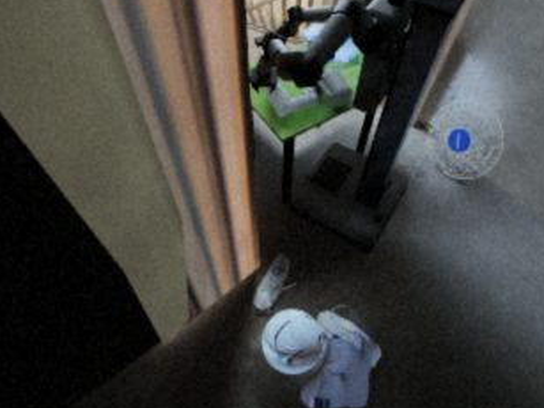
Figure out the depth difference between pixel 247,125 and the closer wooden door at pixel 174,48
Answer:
About 0.334 m further away.
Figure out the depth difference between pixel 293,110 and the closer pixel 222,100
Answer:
About 0.714 m further away.
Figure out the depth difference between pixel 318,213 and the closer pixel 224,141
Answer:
About 0.897 m further away.
